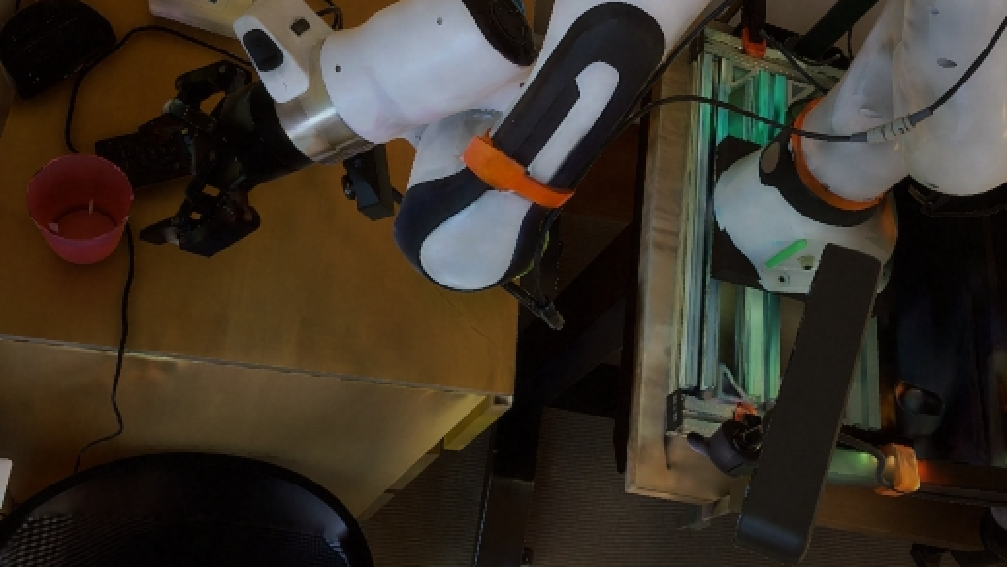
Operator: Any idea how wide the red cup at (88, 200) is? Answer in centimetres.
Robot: 8.4 cm
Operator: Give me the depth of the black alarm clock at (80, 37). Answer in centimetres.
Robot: 97.2 cm
